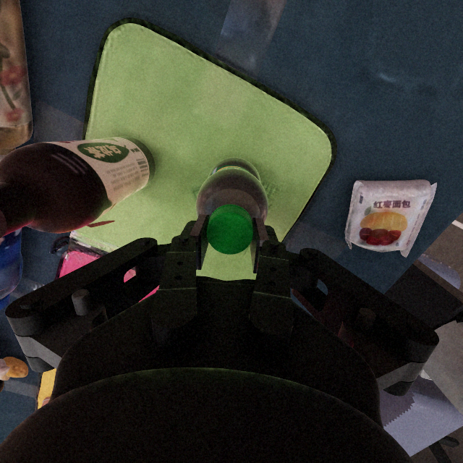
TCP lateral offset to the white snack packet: 20.7 cm to the right.
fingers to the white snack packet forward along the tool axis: 13.5 cm.
